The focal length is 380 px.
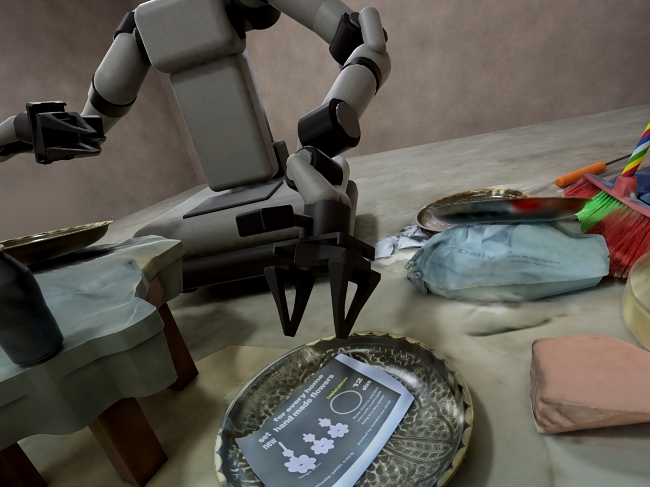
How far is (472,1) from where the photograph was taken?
69.26 inches

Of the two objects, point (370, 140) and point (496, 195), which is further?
point (370, 140)

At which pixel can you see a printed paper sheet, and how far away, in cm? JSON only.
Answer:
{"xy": [323, 443], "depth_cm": 42.1}

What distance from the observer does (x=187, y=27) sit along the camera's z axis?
0.770 m

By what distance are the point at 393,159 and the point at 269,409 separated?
5.459 ft

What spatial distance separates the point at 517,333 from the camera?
1.747 feet

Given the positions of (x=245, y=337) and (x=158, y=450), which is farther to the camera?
(x=245, y=337)

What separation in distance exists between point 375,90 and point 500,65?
1582mm

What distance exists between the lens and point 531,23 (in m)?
1.699

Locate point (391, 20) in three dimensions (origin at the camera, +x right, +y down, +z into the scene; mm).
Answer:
(338, -1129, 1938)

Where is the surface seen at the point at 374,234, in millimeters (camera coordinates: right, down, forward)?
(133, -25, 1031)

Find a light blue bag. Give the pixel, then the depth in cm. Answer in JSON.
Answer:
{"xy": [551, 251], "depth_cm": 58.9}

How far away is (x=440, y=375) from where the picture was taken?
452mm

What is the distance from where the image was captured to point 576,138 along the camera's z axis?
4.657 ft

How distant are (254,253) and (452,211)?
0.399 m

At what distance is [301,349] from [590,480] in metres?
0.344

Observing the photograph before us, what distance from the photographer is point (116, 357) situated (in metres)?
0.363

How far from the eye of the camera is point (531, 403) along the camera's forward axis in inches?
16.04

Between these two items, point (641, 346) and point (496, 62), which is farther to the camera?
point (496, 62)

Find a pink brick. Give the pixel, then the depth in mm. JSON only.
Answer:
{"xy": [565, 392], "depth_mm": 369}
